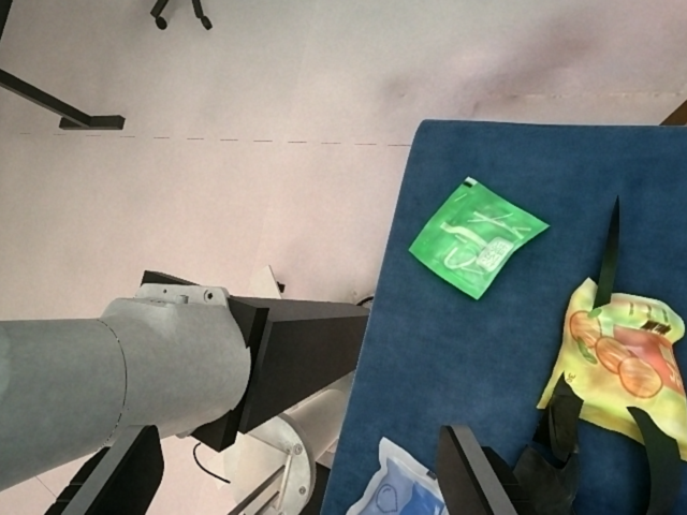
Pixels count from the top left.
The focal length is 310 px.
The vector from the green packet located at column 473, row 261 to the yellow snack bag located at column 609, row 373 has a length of 13 cm.
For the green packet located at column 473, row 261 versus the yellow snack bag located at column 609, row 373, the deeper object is the green packet.
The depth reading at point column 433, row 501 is 29 cm.
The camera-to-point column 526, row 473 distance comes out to 27 cm.
